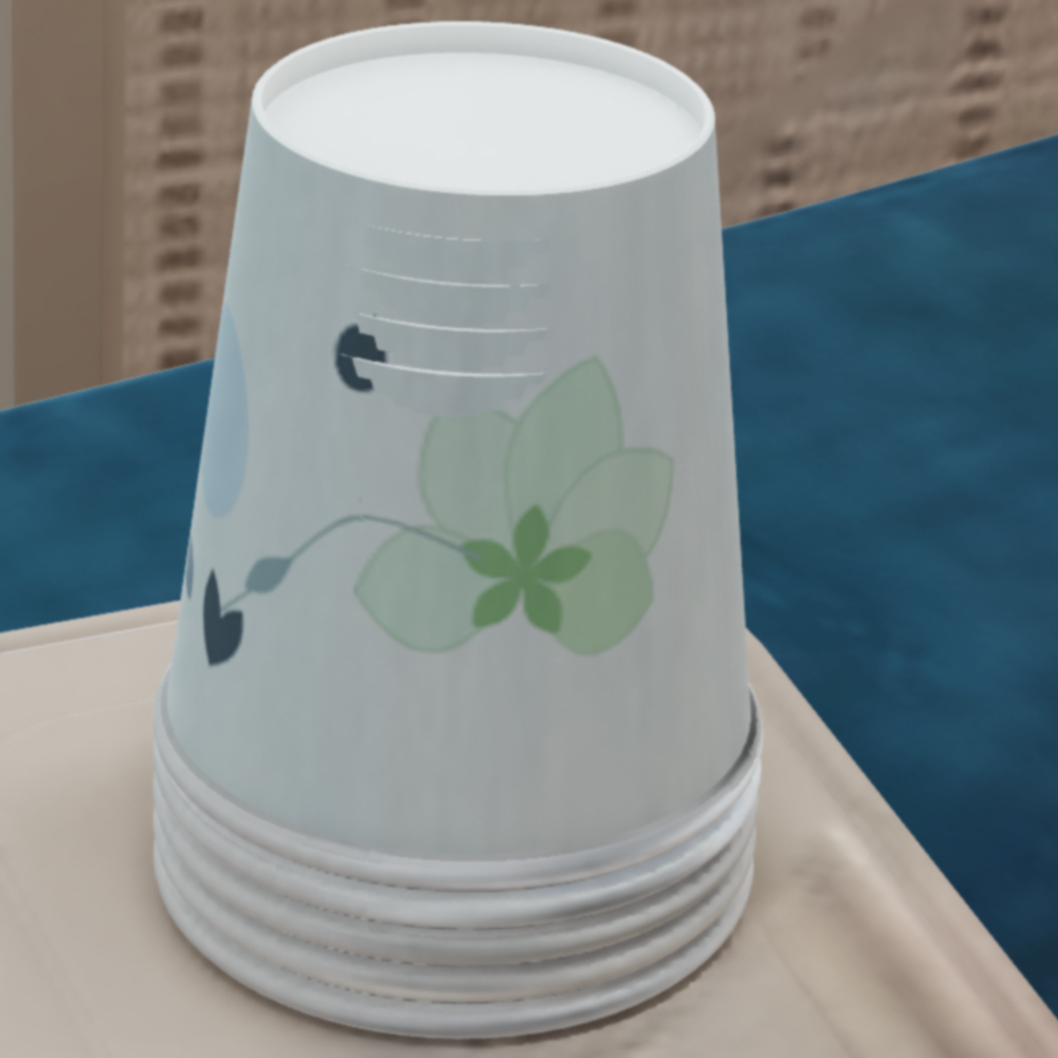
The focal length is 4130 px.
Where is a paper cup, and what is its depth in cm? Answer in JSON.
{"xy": [558, 689], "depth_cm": 44.7}
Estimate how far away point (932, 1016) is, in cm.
47.3
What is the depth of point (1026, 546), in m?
0.669
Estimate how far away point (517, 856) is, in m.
0.452
